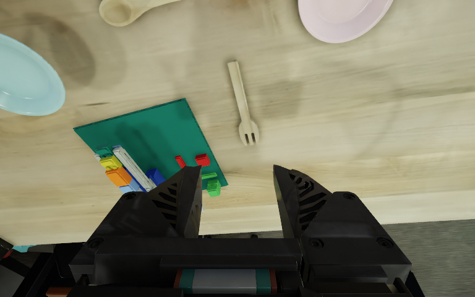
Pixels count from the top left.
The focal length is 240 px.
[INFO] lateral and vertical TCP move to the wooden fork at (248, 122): 0.5 inches right, then 0.5 inches up
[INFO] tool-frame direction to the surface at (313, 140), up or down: down
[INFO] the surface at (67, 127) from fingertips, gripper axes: 8.8 inches left, then 0.0 inches up, then 5.3 inches forward
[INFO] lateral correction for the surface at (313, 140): right
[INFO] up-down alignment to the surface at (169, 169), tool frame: 2.7 inches down
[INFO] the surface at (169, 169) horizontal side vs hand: left
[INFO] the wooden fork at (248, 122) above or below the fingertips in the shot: above
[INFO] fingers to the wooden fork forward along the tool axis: 4.6 inches
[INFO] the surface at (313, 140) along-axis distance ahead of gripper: 5.1 inches
